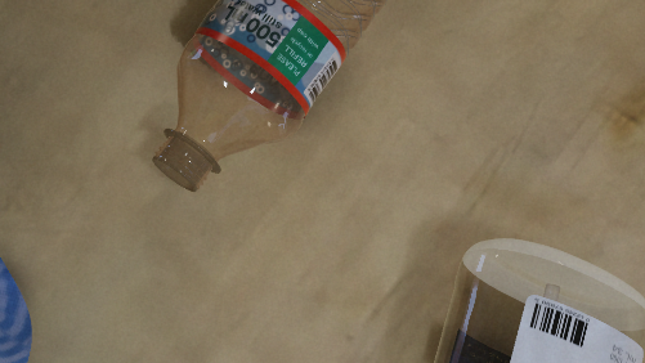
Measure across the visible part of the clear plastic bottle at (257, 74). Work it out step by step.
Physical size ≈ 6.3 cm
Endpoints: (195, 32), (308, 110)
Size in the image = √((308 - 195)² + (110 - 32)²) = 137 px
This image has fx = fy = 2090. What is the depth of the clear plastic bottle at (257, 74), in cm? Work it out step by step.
Distance = focal length · physical size / size in the image = 2090 · 6.3 / 137 = 96.1 cm
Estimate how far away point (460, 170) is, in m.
0.99
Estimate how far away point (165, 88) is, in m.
1.00
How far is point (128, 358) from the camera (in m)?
0.96
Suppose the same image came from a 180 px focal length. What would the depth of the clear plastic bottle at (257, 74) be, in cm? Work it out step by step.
Distance = focal length · physical size / size in the image = 180 · 6.3 / 137 = 8.3 cm
